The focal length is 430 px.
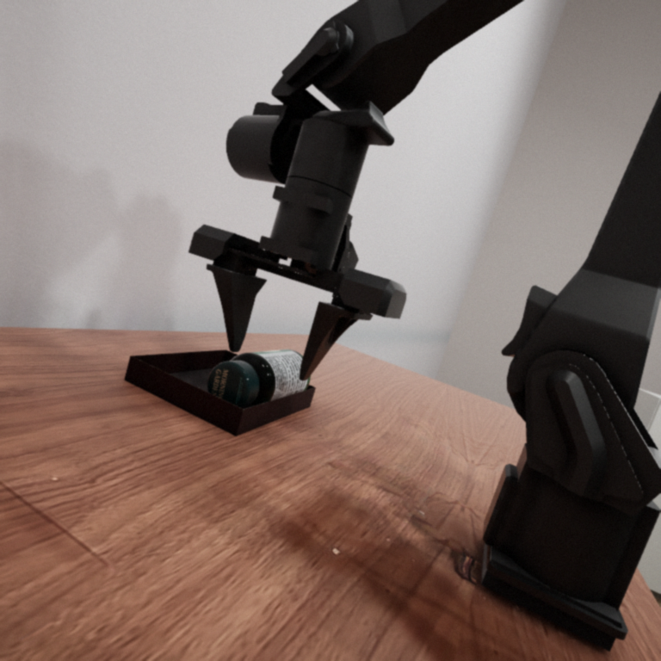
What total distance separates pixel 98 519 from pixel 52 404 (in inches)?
4.89

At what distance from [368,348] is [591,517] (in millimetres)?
1102

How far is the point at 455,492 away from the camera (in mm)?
339

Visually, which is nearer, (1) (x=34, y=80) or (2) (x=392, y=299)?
(2) (x=392, y=299)

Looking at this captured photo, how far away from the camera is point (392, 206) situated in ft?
3.639

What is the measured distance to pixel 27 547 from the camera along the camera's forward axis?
0.164 m

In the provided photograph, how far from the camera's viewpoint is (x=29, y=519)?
178 millimetres

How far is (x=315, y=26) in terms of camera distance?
2.085ft

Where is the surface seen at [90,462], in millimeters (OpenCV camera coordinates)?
(-128, 70, 230)

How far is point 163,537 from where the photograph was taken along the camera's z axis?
0.629ft

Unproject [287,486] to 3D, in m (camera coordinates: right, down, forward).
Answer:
(-0.027, 0.097, 0.269)

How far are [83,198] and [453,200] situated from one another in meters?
1.414

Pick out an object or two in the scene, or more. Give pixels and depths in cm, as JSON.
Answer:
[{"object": "black box", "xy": [152, 370], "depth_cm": 34.6}]

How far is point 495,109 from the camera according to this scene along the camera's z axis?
170.8cm

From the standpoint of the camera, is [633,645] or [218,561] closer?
[218,561]

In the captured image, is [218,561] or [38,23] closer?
[218,561]

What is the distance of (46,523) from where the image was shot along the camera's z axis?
17.9 centimetres

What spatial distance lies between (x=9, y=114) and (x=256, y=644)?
1.376ft
